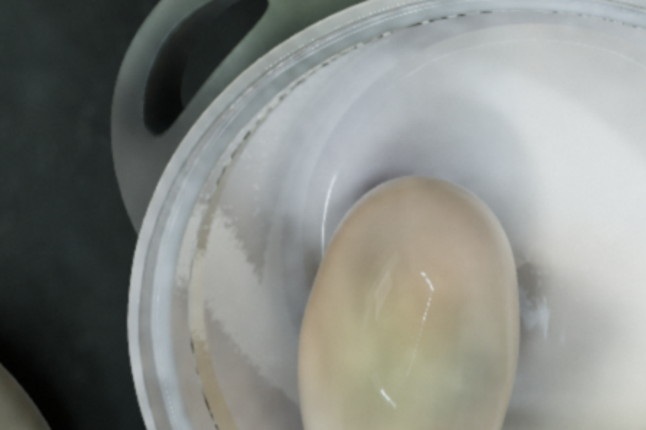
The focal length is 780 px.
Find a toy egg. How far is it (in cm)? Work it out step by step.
Position in the image: (424, 347)
Edges: (300, 325), (517, 361)
Size in pixels = sqrt((517 - 300)^2 + (361 - 325)^2) = 220 px
Real size: about 3.9 cm
Depth = focal length * real size / size in pixels = 780 * 3.9 / 220 = 13.8 cm
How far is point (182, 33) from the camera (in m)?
0.12
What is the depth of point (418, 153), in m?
0.16
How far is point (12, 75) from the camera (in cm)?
17.5
